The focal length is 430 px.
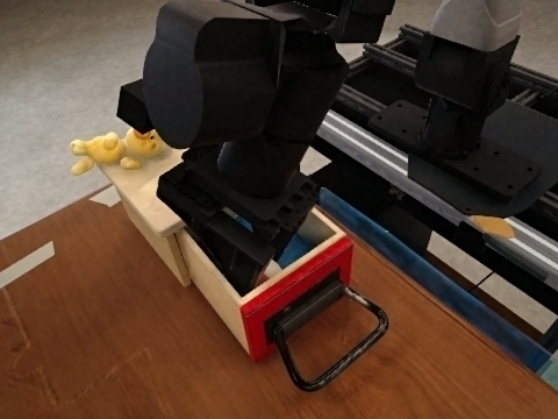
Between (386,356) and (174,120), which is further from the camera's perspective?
(386,356)

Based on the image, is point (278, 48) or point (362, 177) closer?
point (278, 48)

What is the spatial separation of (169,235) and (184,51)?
0.217 metres

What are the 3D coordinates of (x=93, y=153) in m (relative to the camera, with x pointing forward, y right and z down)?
(0.422, -0.185, -0.056)

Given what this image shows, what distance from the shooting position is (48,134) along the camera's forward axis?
5.917 feet

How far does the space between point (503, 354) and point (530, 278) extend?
0.115m

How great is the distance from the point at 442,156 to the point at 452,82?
0.345ft

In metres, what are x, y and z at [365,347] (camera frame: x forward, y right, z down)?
(0.350, 0.070, 0.111)

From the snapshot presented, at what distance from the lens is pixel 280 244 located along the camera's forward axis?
39.1cm

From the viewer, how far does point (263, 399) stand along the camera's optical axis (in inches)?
14.44

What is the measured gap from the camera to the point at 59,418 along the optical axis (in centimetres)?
36.4

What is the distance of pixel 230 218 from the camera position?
0.323 meters

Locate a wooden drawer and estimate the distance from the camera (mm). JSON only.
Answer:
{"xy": [280, 304], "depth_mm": 350}

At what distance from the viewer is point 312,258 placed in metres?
0.361

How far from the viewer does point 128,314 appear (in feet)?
1.410

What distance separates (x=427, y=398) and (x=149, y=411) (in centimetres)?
23.4

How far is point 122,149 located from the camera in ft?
1.430

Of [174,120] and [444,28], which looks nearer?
[174,120]
